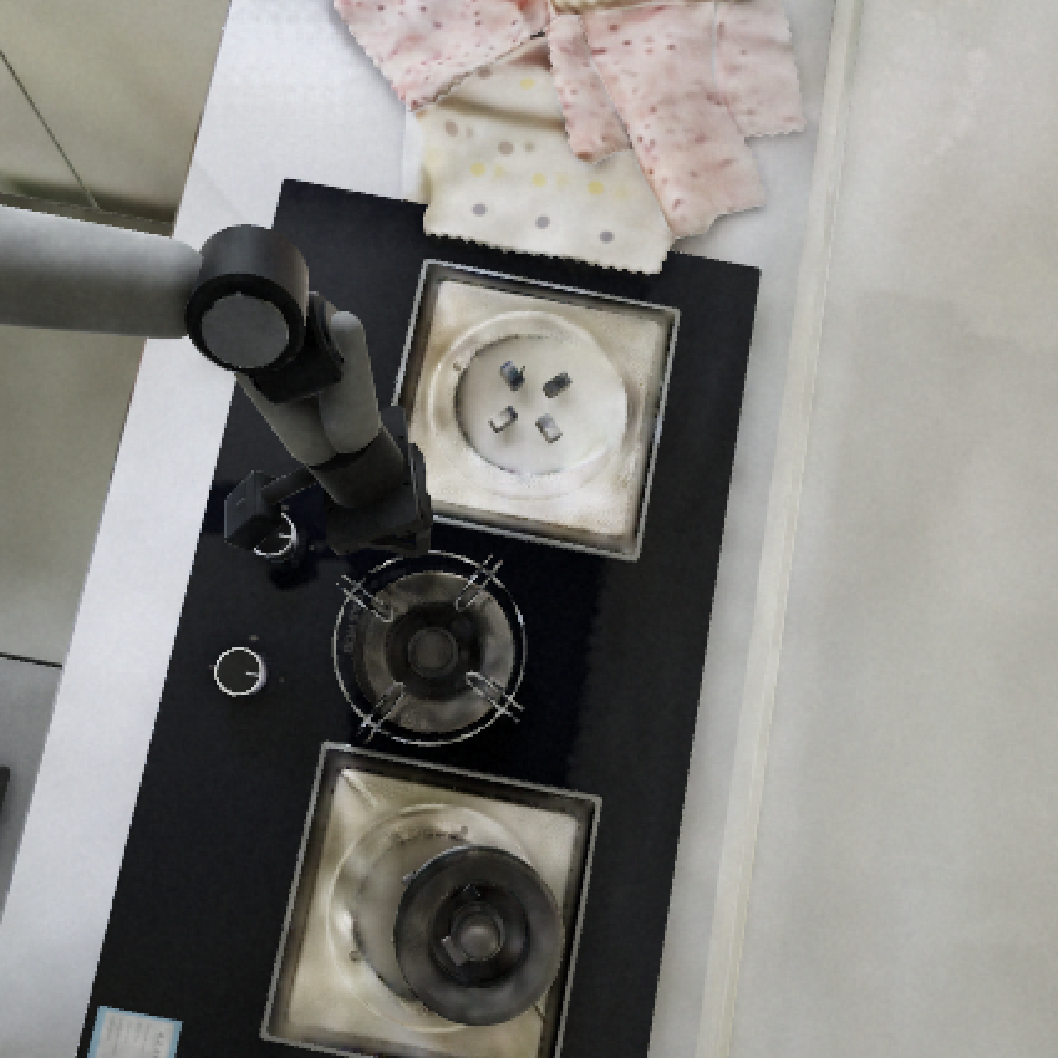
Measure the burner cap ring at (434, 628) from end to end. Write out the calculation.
True size ≈ 12.3 cm
Opposite edges: (433, 573), (433, 731)
Size in the image = 731 − 573 = 158 px
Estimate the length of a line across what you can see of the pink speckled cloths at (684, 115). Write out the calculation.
True size ≈ 22.2 cm
Opposite edges: (570, 136), (801, 95)
Size in the image = √((801 − 570)² + (136 − 95)²) = 235 px
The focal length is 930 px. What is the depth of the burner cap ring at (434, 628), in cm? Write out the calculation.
Distance = focal length × true size / size in the image = 930 × 12.3 / 158 = 72.4 cm
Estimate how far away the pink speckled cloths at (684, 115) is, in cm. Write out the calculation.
Distance = focal length × true size / size in the image = 930 × 22.2 / 235 = 87.9 cm
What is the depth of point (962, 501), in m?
0.512
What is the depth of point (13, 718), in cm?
144.5
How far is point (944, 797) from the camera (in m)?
0.477
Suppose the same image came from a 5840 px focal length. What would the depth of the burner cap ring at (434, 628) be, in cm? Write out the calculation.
Distance = focal length × true size / size in the image = 5840 × 12.3 / 158 = 454.6 cm
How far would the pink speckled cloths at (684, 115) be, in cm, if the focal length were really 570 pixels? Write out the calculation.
Distance = focal length × true size / size in the image = 570 × 22.2 / 235 = 53.8 cm
